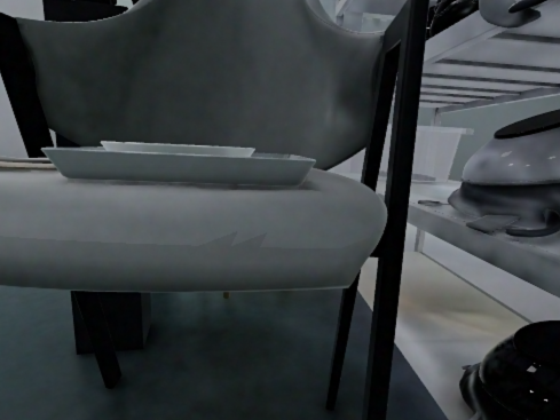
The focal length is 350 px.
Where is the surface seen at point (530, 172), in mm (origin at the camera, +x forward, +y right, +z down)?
(621, 447, -66)

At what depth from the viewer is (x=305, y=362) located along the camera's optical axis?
2.613 feet

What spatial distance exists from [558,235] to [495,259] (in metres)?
0.142

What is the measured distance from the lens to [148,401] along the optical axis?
65.9 cm

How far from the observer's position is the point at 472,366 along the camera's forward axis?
0.845 metres

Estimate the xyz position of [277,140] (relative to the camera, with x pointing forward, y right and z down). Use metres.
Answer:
(0.621, -0.003, -0.119)

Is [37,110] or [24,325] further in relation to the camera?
[24,325]

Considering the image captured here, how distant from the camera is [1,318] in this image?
0.946m

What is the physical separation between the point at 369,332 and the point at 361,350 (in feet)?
0.328

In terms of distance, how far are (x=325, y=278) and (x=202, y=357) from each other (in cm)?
70.3

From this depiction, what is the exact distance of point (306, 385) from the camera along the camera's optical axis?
0.717m

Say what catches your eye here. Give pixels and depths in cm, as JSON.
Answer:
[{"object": "grey tray", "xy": [298, 172], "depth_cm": 28.6}, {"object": "glossy rounded container", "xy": [552, 185], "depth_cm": 61.0}]

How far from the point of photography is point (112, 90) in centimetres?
59.1

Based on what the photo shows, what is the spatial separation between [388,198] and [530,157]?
467 mm

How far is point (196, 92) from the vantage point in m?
0.660

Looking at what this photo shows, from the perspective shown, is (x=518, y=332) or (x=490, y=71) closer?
(x=518, y=332)

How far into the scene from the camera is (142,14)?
2.005 feet

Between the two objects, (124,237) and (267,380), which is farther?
(267,380)
